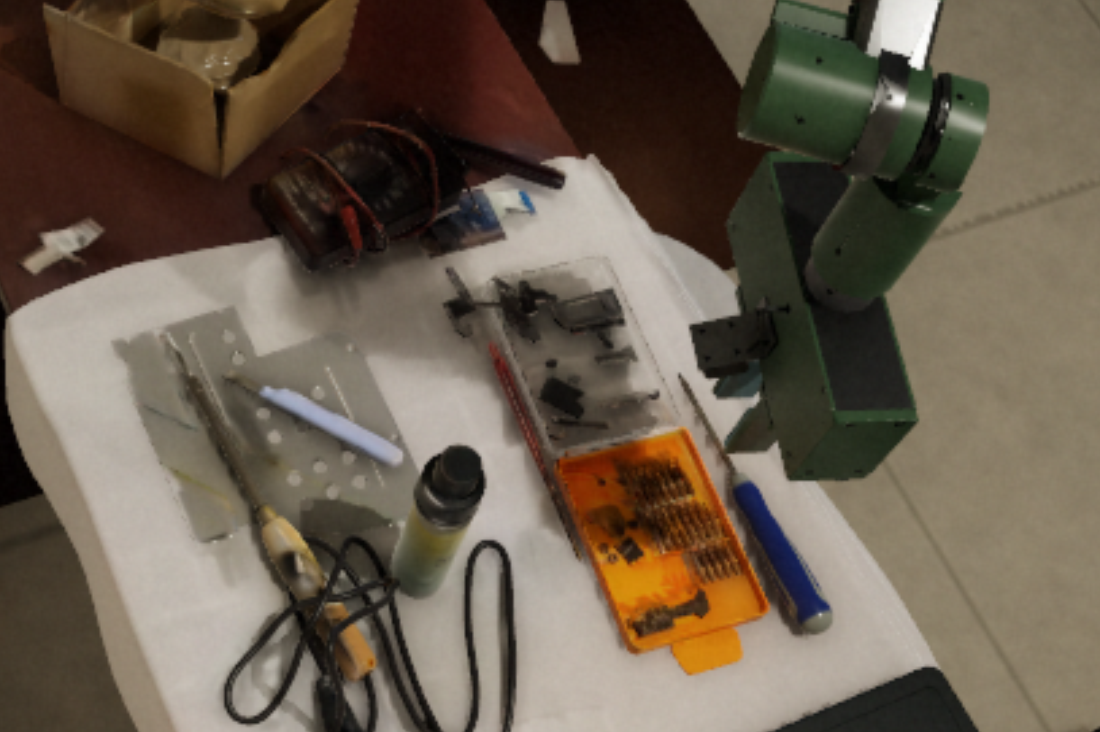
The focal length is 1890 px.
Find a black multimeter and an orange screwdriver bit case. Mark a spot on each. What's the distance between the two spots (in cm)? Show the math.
Black multimeter: at (312, 236), depth ≈ 119.2 cm
Orange screwdriver bit case: at (655, 455), depth ≈ 115.8 cm
Gap in the image plane ≈ 24.8 cm
Depth gap = 119.2 - 115.8 = 3.4 cm
Straight-line distance = sqrt(gap in the image plane^2 + depth gap^2) = sqrt(24.8^2 + 3.4^2) = 25.0 cm
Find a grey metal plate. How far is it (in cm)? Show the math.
Position in the image: (155, 379)
Opposite edges: (162, 471), (375, 380)
Size in the image = sqrt((375 - 162)^2 + (471 - 380)^2) = 232 px
Physical size ≈ 14.5 cm
Depth = focal length * physical size / size in the image = 1890 * 14.5 / 232 = 118.1 cm
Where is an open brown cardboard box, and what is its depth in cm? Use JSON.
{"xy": [225, 60], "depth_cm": 124.6}
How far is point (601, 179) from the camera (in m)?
1.27
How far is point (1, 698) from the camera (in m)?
1.78
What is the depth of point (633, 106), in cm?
224.0
